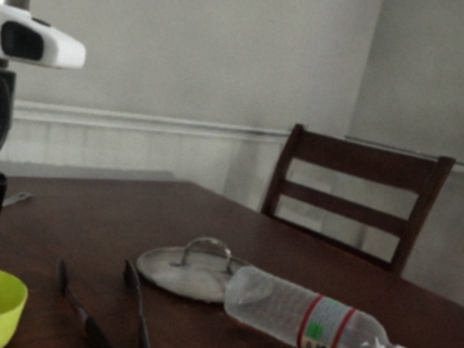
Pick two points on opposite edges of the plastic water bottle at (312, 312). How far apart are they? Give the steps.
Actual size ≈ 6.1 cm
Opposite edges: (298, 347), (320, 294)
Apparent size = √((320 − 298)² + (347 − 294)²) = 57 px
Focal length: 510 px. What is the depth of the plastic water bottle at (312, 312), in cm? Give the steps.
Depth = focal length × actual size ÷ apparent size = 510 × 6.1 ÷ 57 = 54.6 cm
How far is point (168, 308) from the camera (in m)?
0.605
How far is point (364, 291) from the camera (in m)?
0.769
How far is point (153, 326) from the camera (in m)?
0.557
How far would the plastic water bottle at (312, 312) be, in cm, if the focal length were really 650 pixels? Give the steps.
Depth = focal length × actual size ÷ apparent size = 650 × 6.1 ÷ 57 = 69.6 cm
